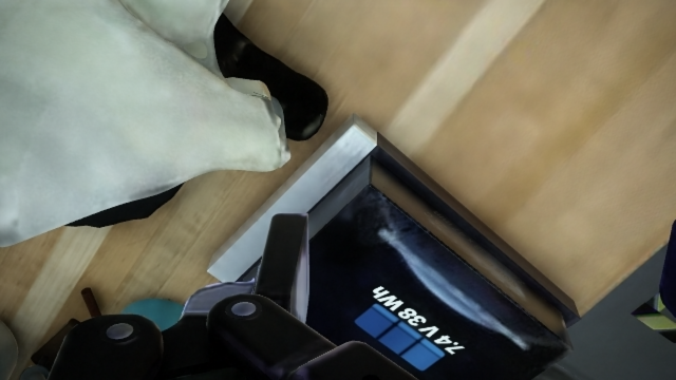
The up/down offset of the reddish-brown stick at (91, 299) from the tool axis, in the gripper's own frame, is 0.19 meters down.
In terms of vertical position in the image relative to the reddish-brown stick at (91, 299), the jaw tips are further up.
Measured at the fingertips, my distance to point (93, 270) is 0.39 meters.
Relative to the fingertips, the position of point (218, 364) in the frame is lower.
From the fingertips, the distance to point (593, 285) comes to 0.34 meters.
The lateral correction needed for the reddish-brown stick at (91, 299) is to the left.
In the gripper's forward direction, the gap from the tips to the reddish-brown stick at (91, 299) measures 0.28 meters.
